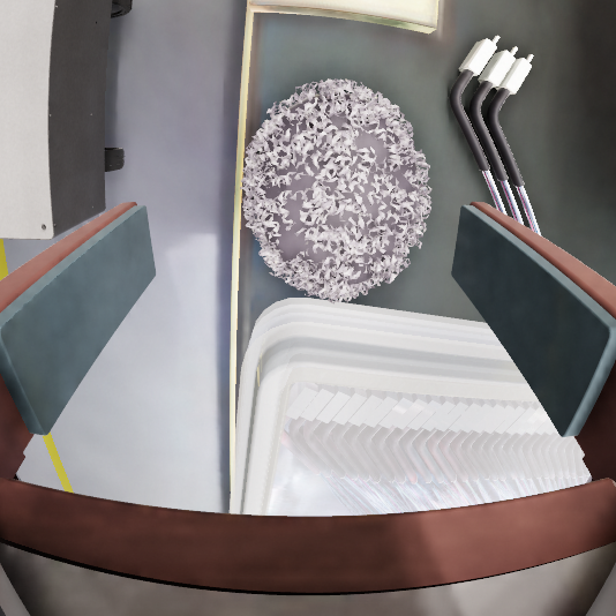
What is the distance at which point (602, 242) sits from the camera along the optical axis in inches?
7.35

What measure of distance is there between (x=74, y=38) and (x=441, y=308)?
64.9cm

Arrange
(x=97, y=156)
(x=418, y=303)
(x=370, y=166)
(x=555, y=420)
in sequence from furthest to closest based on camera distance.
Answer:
(x=97, y=156)
(x=418, y=303)
(x=370, y=166)
(x=555, y=420)

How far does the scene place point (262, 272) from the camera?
7.54 inches

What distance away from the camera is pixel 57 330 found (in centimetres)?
5.4

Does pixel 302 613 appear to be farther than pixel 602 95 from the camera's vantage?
No

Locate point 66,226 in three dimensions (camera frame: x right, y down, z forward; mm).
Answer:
(-388, -132, 558)

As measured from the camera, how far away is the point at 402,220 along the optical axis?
0.493ft

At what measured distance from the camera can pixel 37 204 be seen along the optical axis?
50.2cm

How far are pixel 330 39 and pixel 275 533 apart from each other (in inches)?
7.06

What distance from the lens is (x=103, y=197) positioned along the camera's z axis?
68.0 centimetres

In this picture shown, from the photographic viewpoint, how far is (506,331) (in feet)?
0.234

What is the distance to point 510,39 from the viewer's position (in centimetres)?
14.3

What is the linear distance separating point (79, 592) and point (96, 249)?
64mm

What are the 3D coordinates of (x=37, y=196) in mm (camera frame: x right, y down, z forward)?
(-408, -170, 497)

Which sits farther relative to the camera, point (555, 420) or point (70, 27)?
point (70, 27)

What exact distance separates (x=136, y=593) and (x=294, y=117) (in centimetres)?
14.9
